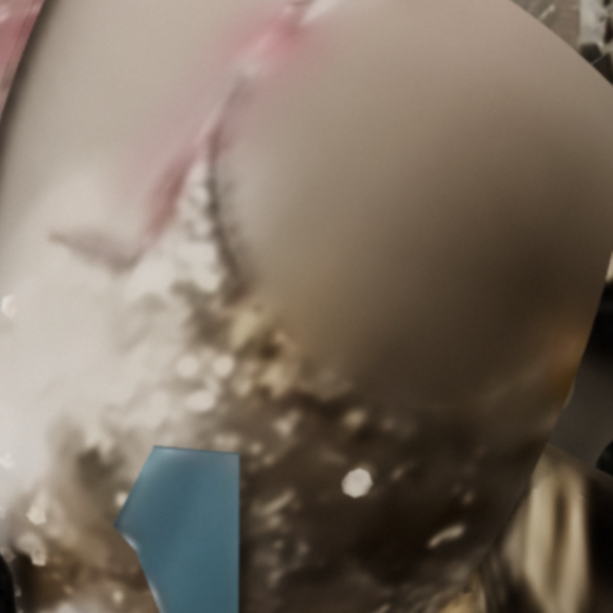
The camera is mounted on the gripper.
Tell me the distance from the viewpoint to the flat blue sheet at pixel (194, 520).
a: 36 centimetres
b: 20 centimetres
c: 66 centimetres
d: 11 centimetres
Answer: d
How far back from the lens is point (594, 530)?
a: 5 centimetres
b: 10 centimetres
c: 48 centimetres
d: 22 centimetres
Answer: b
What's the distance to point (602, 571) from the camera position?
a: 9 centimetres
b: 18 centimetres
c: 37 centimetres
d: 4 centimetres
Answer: a
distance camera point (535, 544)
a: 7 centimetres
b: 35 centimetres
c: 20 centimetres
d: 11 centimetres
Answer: d
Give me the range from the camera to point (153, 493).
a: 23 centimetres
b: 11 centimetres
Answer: b
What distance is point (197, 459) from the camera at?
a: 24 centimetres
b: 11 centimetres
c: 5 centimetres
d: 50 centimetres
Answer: b
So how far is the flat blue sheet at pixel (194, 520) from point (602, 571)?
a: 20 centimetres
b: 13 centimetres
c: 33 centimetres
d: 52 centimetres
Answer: b
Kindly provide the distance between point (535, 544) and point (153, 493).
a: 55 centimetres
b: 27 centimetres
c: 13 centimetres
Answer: c
